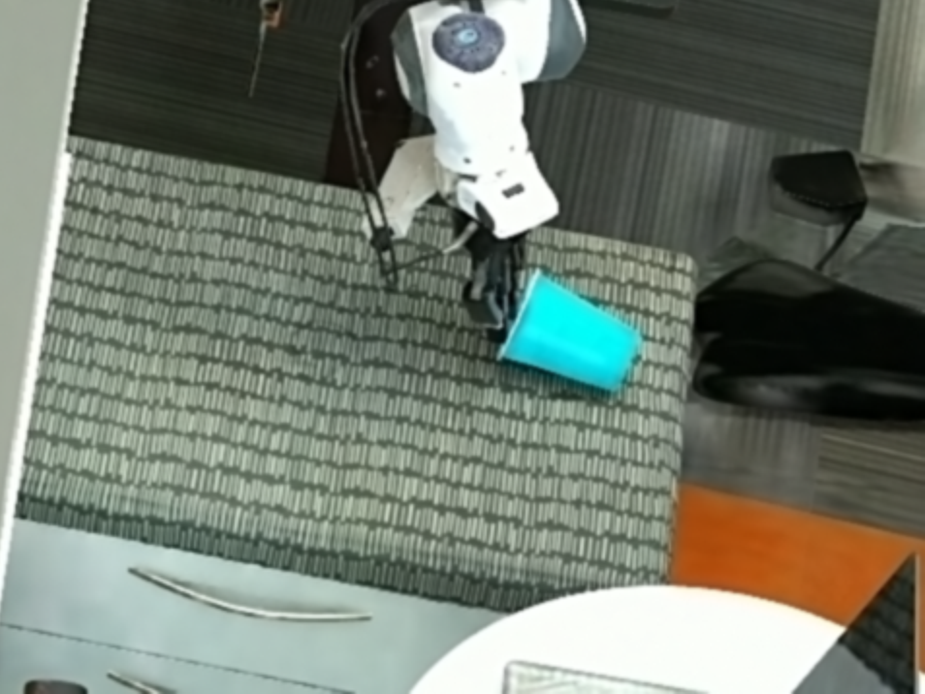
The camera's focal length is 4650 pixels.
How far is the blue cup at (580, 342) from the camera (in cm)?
449.6
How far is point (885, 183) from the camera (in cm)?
563.7
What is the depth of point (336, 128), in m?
4.926
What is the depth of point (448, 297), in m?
4.546
